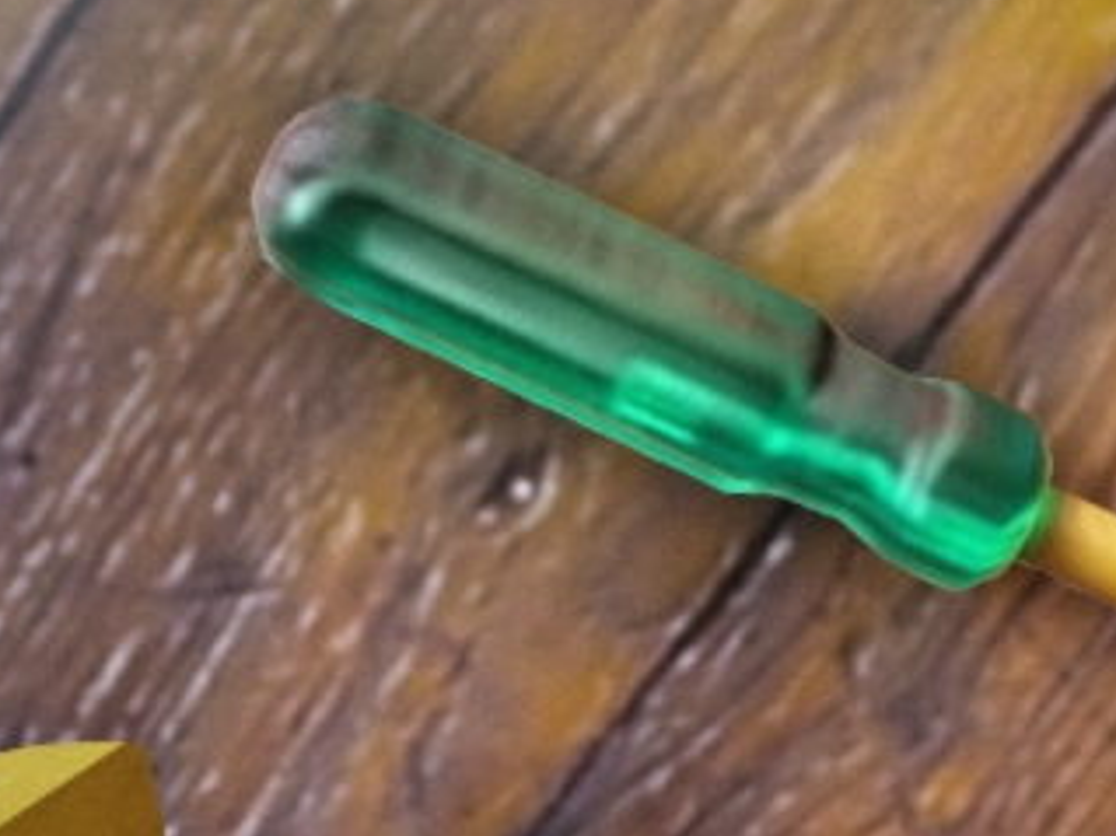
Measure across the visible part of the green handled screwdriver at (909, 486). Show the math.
Real size: about 1.7 cm
Opposite edges: (878, 553), (959, 381)
Apparent size = sqrt((959 - 878)^2 + (553 - 381)^2) = 190 px
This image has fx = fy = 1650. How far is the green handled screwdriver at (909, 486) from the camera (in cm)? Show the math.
Distance = focal length * real size / apparent size = 1650 * 1.7 / 190 = 14.8 cm
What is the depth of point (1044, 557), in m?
0.147
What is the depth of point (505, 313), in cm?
13.9
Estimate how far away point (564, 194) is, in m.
0.144
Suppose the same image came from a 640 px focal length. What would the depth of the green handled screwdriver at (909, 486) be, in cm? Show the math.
Distance = focal length * real size / apparent size = 640 * 1.7 / 190 = 5.7 cm
